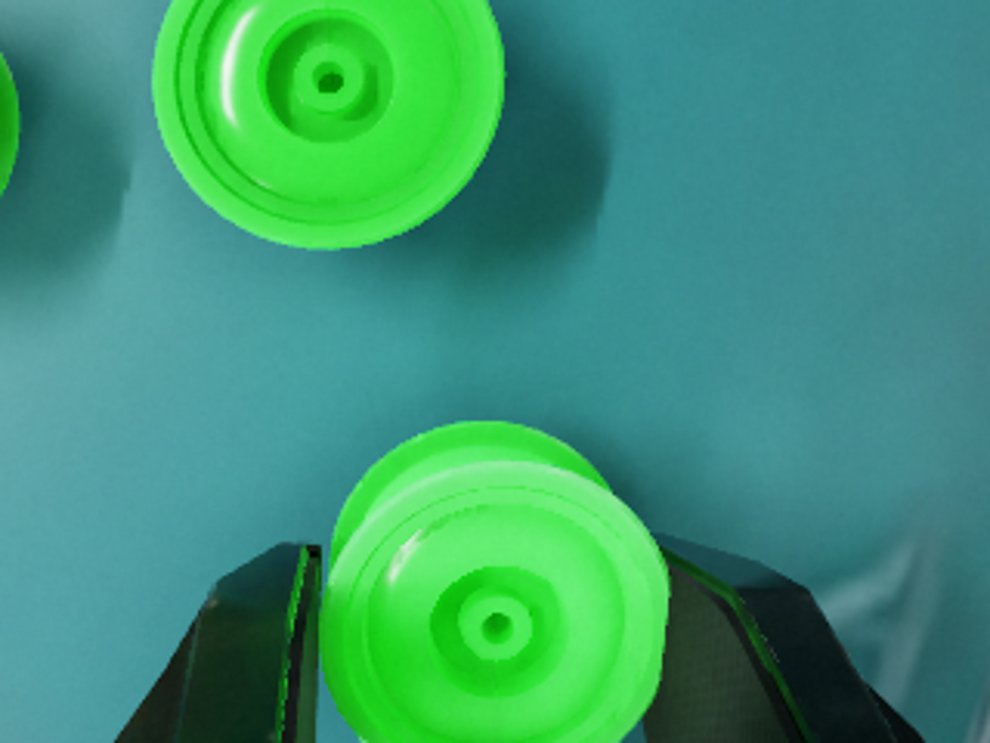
Is the green hub near (261, 72) left or right of the gripper, and by how much? Answer in a sentence.
Answer:
The sideways correction needed to align the end effector with the green hub near (261, 72) is 23 mm left.
how far is the green hub near (261, 72) in front of gripper along the direction its pointing
Answer in a sentence.
Answer:
Along the tool axis, the green hub near (261, 72) sits beyond the tool tip by 9 mm.
how much up/down does the arm need to go, in the tool frame, to face the green hub near (261, 72) straight on
Answer in a sentence.
Answer:
Relative to where the jaws point in the wrist view, the green hub near (261, 72) is 50 mm up.
